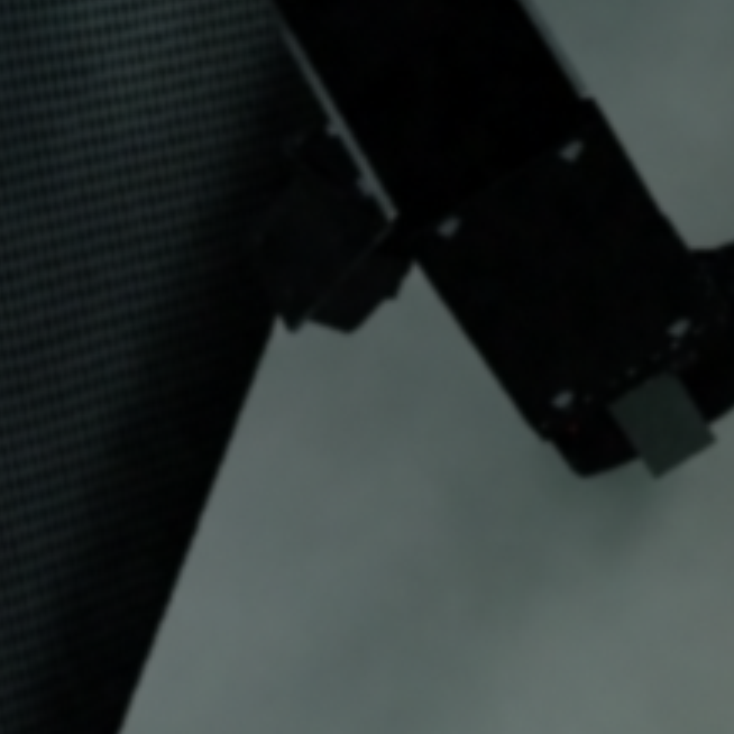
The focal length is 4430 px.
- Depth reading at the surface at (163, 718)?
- 101.0cm
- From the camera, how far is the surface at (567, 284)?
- 84.3cm
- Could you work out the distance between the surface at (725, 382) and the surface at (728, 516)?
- 5.9cm
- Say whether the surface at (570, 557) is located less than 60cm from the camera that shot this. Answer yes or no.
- no
